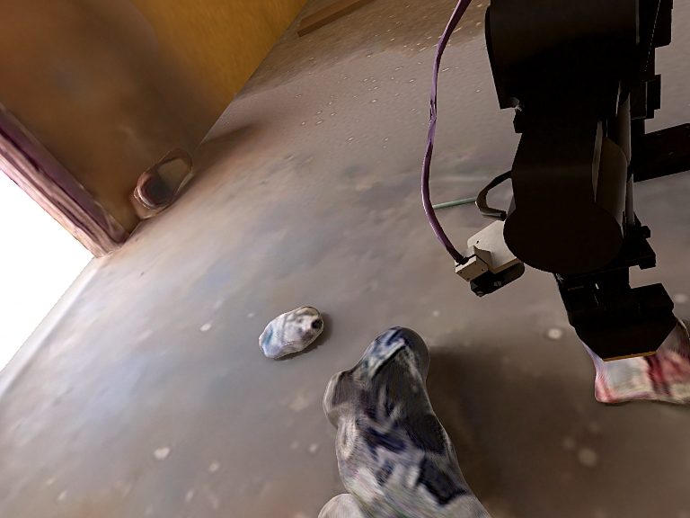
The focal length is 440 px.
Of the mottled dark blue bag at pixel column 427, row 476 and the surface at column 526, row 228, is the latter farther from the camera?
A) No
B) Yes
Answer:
A)
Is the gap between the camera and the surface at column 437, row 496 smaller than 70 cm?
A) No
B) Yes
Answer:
B)
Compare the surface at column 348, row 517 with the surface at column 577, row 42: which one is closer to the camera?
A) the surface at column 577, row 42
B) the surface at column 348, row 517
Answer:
A)
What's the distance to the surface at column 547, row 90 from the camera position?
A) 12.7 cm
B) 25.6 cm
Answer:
B)
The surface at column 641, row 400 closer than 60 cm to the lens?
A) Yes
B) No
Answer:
A)
